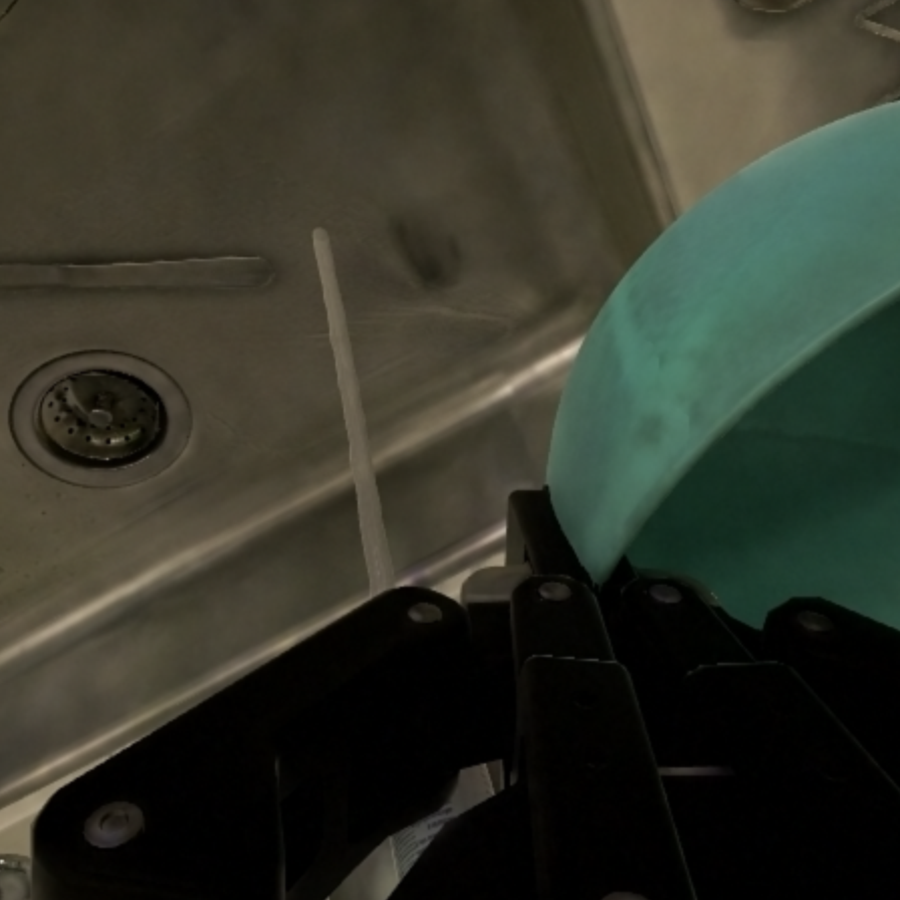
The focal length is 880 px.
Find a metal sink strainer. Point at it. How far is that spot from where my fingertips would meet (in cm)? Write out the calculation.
Where the fingertips would meet: pixel (549, 536), depth ≈ 16.8 cm
Metal sink strainer: pixel (119, 402), depth ≈ 62.0 cm
Ahead = object depth - fingertip depth = 62.0 - 16.8 = 45.2 cm
Right of the fingertips ≈ -23.1 cm
Down from the fingertips ≈ -0.1 cm
Distance = √(ahead² + right² + down²) = √(45.2² + (-23.1)² + (-0.1)²) = 50.8 cm
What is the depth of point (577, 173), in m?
0.528
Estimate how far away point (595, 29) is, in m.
0.379
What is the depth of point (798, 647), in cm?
11.3
